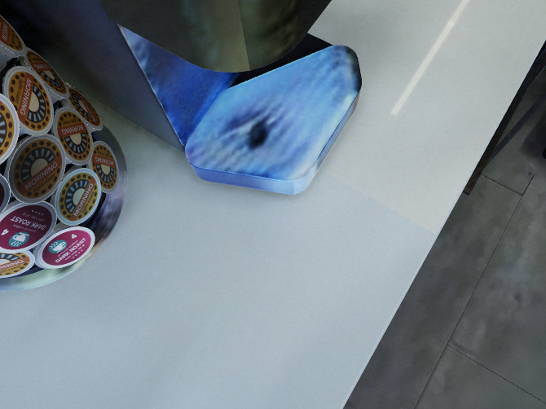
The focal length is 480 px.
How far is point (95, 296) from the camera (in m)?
0.47
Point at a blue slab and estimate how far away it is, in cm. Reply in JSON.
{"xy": [284, 116], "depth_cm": 47.6}
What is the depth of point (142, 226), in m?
0.49
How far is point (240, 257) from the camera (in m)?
0.47
